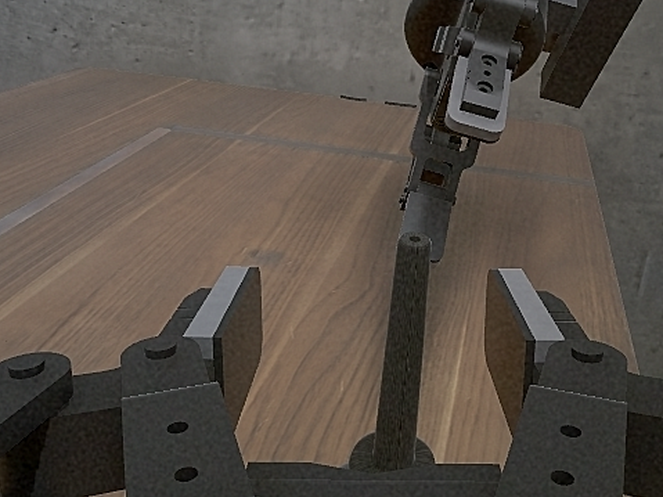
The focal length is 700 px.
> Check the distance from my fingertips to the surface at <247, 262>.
38.8 cm in a straight line.
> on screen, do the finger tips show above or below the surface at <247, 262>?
In the shot, the finger tips are below the surface at <247, 262>.
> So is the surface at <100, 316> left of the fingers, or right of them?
Looks like left.
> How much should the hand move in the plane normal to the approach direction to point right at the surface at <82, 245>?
In the end effector's frame, pointing the fingers straight at the surface at <82, 245> calls for a shift of 22.1 cm to the left and 10.8 cm down.
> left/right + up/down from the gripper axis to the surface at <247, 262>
To line the gripper up with the surface at <247, 262> in its own frame, it should move 9.5 cm to the left and 11.9 cm down.
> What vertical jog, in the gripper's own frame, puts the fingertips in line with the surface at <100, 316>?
I'd say 12.4 cm down.
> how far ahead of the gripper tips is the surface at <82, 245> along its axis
36.5 cm from the fingertips.
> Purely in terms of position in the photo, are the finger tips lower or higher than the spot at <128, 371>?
In the photo, the finger tips appear higher than the spot at <128, 371>.
